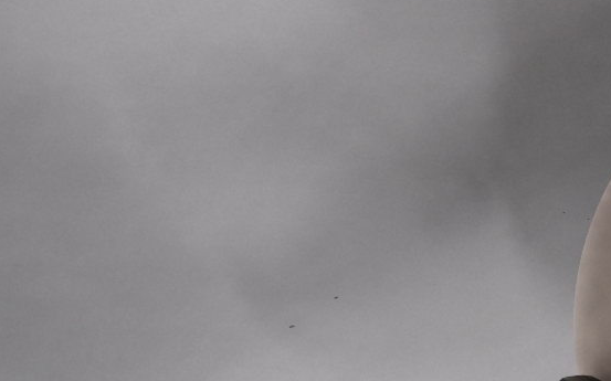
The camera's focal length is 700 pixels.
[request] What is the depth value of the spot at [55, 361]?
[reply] 20.0 centimeters
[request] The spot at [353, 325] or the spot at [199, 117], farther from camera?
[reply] the spot at [353, 325]
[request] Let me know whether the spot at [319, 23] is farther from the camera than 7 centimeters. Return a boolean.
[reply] true
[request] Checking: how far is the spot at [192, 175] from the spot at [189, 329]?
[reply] 6.0 centimeters
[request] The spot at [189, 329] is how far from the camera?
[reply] 20.2 centimeters
